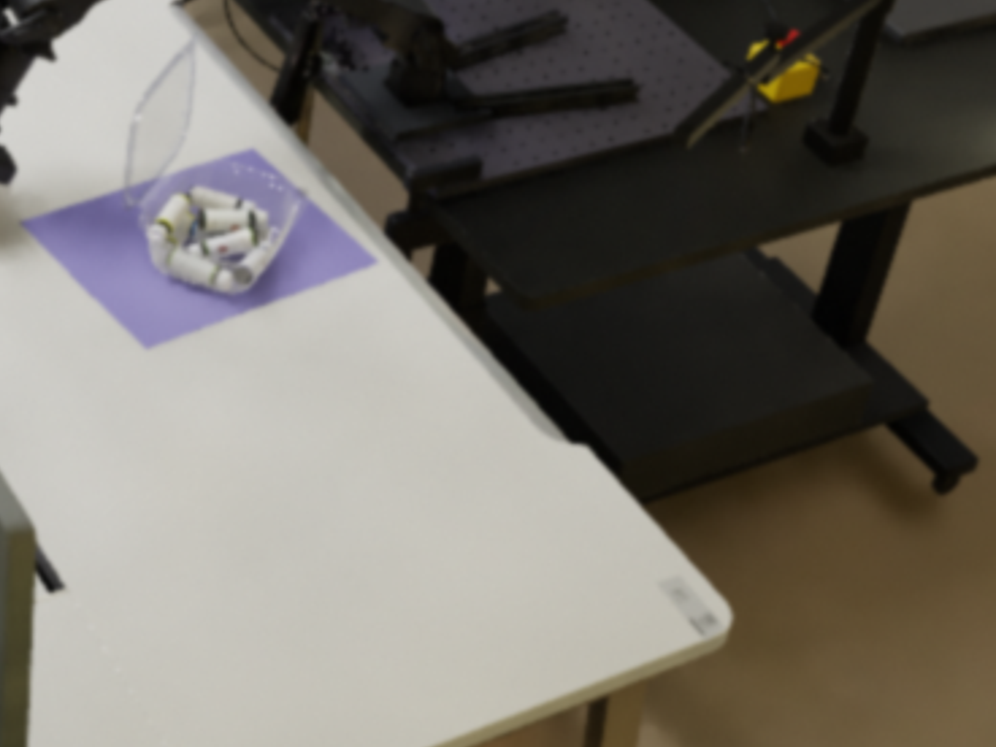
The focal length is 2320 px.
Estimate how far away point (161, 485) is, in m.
2.353
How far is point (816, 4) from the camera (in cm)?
334.3
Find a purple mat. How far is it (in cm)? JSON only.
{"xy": [117, 277], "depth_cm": 261.2}
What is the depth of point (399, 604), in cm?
227.2
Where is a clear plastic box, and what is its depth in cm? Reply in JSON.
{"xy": [147, 158], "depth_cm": 261.8}
